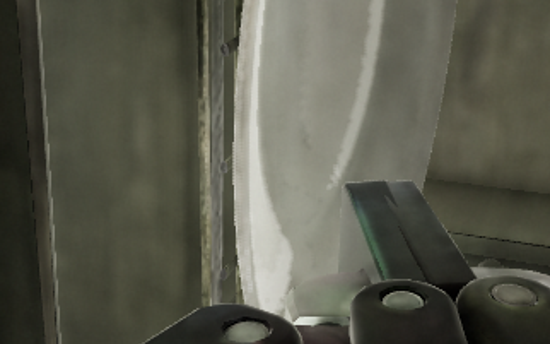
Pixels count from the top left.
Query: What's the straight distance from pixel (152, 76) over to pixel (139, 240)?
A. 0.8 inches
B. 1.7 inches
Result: B.
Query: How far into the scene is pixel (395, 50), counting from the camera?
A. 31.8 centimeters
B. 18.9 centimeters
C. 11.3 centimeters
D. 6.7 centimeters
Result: A.
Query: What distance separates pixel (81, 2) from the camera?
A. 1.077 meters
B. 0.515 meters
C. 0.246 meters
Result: C.
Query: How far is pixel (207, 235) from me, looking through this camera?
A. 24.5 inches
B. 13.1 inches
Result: B.
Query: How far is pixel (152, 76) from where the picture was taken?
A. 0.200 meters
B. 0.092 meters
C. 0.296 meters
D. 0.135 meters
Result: C.
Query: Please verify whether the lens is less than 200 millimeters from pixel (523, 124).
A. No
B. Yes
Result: A.
